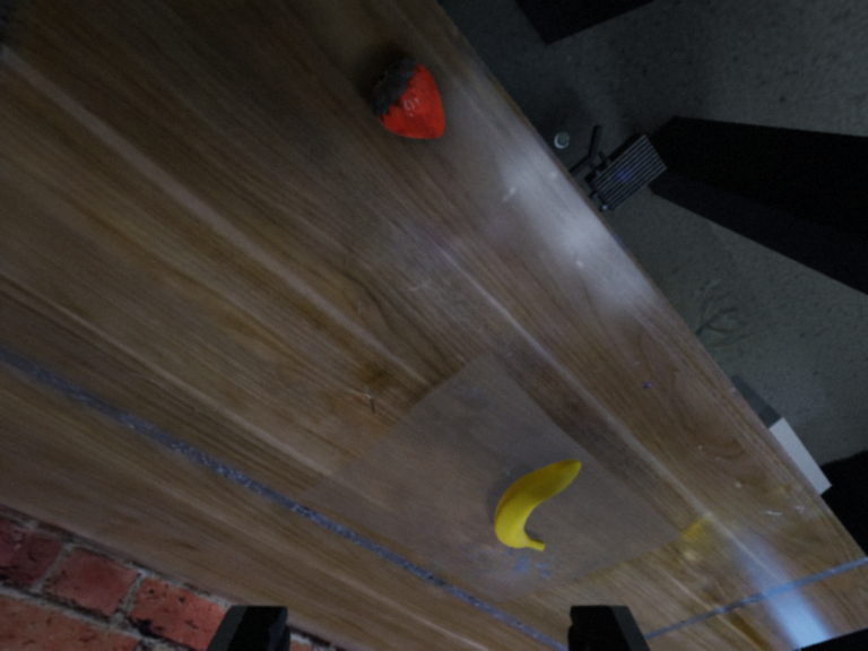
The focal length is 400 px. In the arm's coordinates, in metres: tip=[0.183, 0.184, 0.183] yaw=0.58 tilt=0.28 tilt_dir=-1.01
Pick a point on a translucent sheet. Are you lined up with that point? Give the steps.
Translucent sheet: at (426, 460)
Where the gripper would land: (434, 268)
Error right in the picture ≈ -0.010 m
Error up in the picture ≈ -0.234 m
Picture right, in the arm's axes = (cos(yaw), sin(yaw)) = (cos(0.58), sin(0.58)) = (0.836, 0.548)
Picture up, in the arm's axes = (-sin(yaw), cos(yaw)) = (-0.548, 0.836)
Move = error right · picture right + error up · picture up = -0.010 · (0.836, 0.548) + (-0.234) · (-0.548, 0.836) = (0.120, -0.201) m
Target = tip + move = (0.183, 0.184) + (0.120, -0.201) = (0.303, -0.017) m
Distance to move = √(0.120² + (-0.201)²) = 0.234 m
Lined up (within 0.02 m)? 0.234 ≥ 0.02, so no
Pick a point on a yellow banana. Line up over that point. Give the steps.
Yellow banana: at (520, 503)
Where the gripper would land: (434, 268)
Error right in the picture ≈ 0.096 m
Error up in the picture ≈ -0.268 m
Picture right, in the arm's axes = (cos(yaw), sin(yaw)) = (cos(0.58), sin(0.58)) = (0.836, 0.548)
Picture up, in the arm's axes = (-sin(yaw), cos(yaw)) = (-0.548, 0.836)
Move = error right · picture right + error up · picture up = 0.096 · (0.836, 0.548) + (-0.268) · (-0.548, 0.836) = (0.227, -0.171) m
Target = tip + move = (0.183, 0.184) + (0.227, -0.171) = (0.410, 0.013) m
Distance to move = √(0.227² + (-0.171)²) = 0.284 m
Already lined up (within 0.02 m)? 0.284 ≥ 0.02, so no
